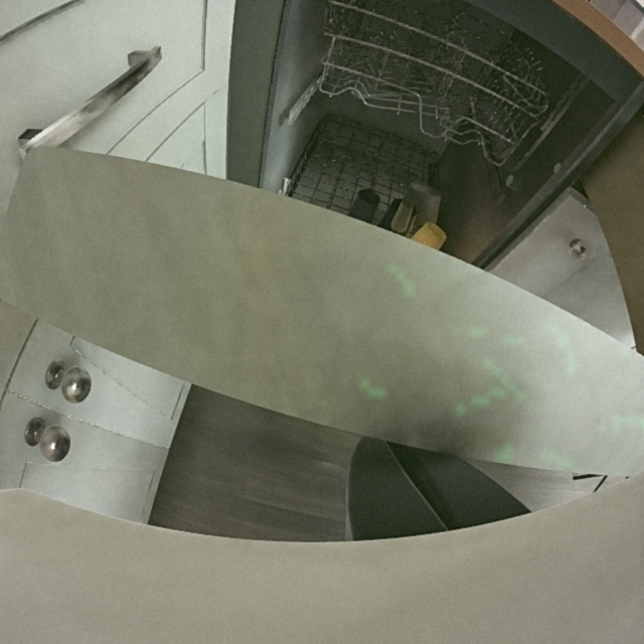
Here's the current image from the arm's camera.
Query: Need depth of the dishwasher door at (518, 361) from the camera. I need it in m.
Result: 0.090m
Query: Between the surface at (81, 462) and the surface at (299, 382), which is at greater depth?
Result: the surface at (81, 462)
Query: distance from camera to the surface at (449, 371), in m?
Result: 0.089m
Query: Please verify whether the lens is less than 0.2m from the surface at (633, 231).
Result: no
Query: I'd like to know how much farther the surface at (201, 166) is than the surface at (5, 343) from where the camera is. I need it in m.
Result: 0.244m
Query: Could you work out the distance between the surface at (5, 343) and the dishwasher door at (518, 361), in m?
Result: 0.267m
